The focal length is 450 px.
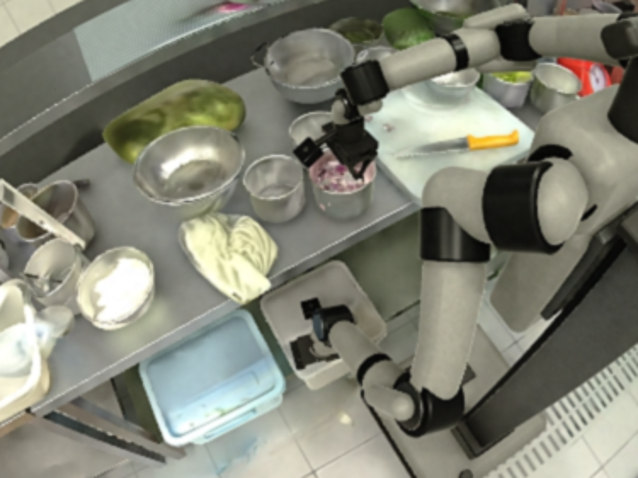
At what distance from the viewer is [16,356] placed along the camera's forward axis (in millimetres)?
696

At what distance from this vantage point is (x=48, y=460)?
1207 mm

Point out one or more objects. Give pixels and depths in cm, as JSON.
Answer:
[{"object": "steel bowl", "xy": [97, 271], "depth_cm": 85.3}, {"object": "steel colander", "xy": [296, 53], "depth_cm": 120.3}]

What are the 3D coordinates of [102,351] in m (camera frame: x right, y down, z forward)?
(-0.431, 0.216, 0.793)

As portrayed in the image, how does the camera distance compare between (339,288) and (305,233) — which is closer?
(305,233)

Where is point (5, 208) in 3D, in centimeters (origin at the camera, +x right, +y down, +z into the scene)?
(-83.1, -10.9, 98.8)

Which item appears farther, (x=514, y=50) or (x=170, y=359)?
(x=170, y=359)

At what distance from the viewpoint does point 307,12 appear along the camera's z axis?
2.022 m

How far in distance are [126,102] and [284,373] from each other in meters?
1.405

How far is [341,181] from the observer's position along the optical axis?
90.6 centimetres

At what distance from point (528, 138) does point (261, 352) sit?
90.6cm

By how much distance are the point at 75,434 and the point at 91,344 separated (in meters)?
0.338

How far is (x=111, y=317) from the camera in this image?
776mm

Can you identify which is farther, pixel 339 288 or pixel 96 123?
pixel 96 123

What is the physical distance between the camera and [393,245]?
1596 mm

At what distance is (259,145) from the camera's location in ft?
3.548

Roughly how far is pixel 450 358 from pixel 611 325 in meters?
0.245

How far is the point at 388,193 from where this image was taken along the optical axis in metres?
0.958
